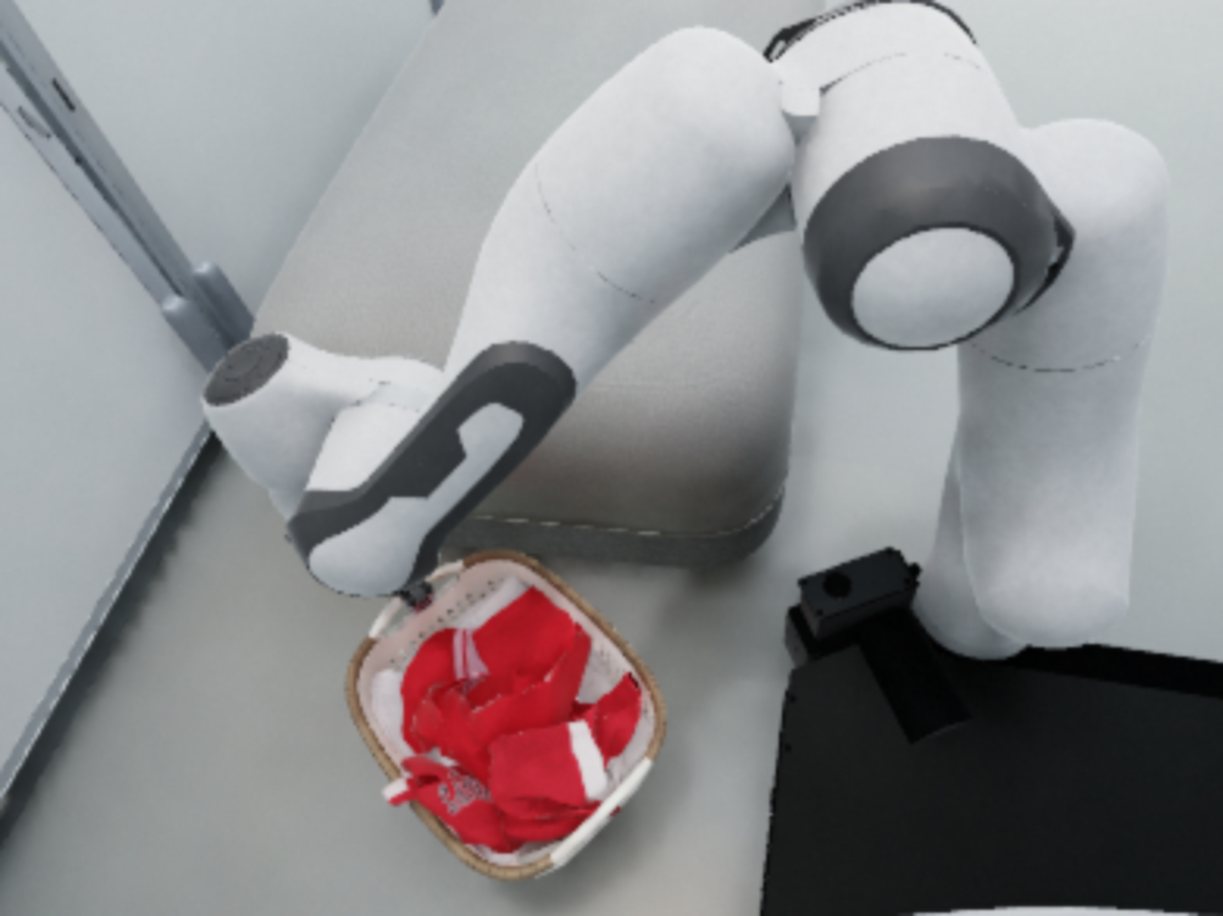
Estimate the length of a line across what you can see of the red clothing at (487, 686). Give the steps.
Physical size ≈ 20.0 cm
Endpoints: (411, 749), (572, 619)
Apparent size = √((572 − 411)² + (749 − 619)²) = 207 px
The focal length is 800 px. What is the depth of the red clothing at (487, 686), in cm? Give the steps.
Depth = focal length × physical size / apparent size = 800 × 20.0 / 207 = 77.3 cm
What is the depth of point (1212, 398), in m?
1.075
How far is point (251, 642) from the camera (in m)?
0.986
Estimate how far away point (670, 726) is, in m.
0.882
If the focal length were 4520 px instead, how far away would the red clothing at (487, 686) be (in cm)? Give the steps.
Depth = focal length × physical size / apparent size = 4520 × 20.0 / 207 = 436.7 cm
